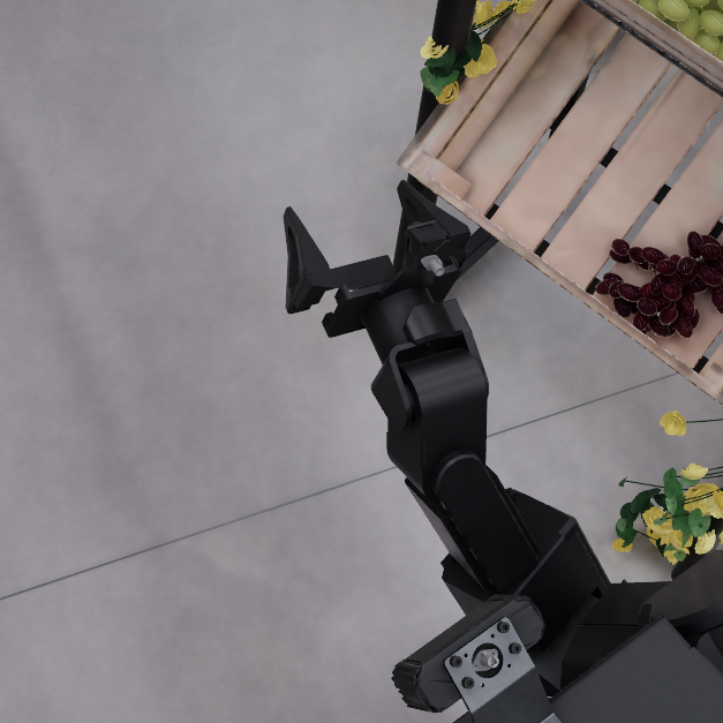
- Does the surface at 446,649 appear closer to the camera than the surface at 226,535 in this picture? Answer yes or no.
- Yes.
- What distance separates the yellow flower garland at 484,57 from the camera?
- 1.74 m.
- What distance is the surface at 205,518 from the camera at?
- 2.06 m.
